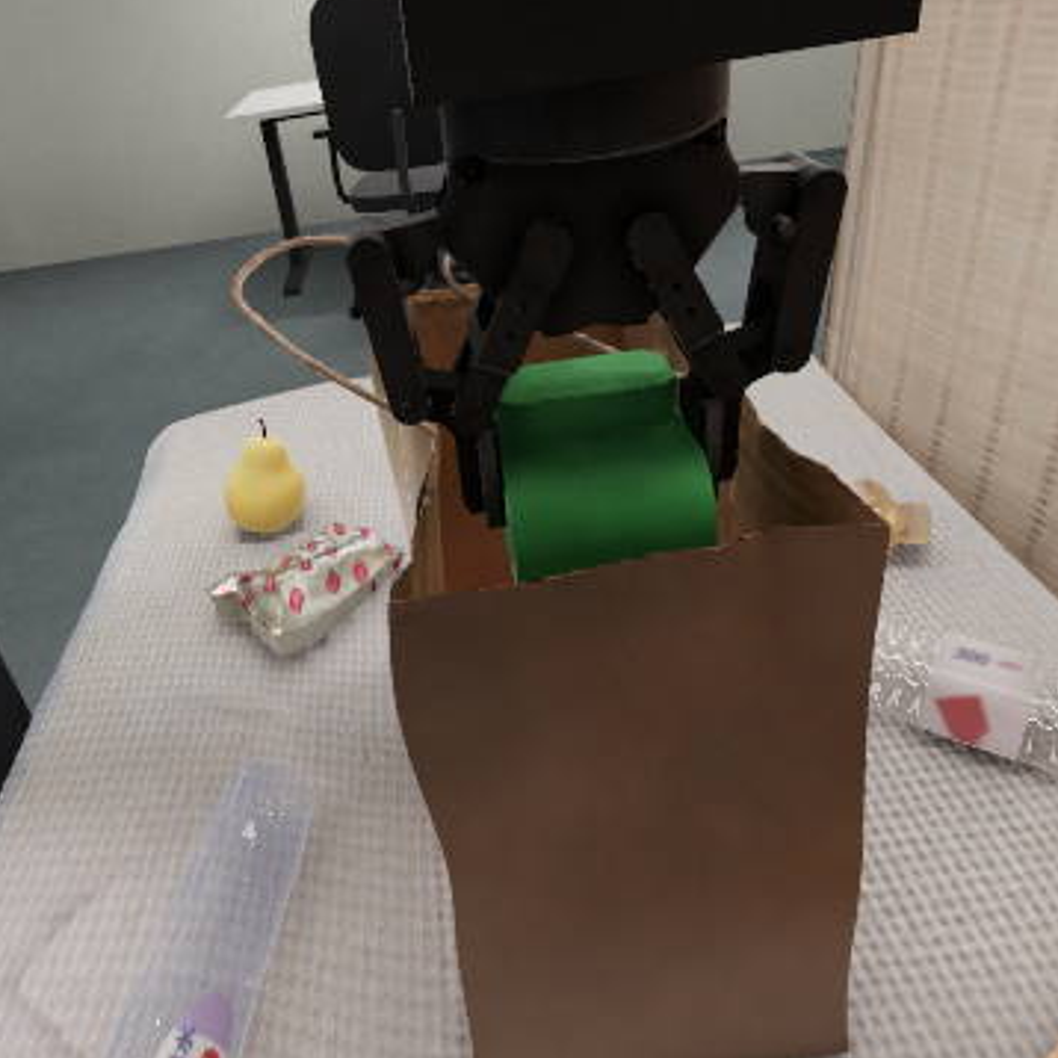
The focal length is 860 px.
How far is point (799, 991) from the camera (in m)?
0.35
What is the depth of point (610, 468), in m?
0.27
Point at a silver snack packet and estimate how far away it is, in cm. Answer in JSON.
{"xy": [341, 571], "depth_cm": 67.9}
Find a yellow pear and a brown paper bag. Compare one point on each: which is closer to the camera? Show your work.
Yellow pear: pixel (270, 492), depth ≈ 75.8 cm
Brown paper bag: pixel (619, 861), depth ≈ 30.9 cm
Compare the depths: 30.9 < 75.8
Closer to the camera: brown paper bag
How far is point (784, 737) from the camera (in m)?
0.28
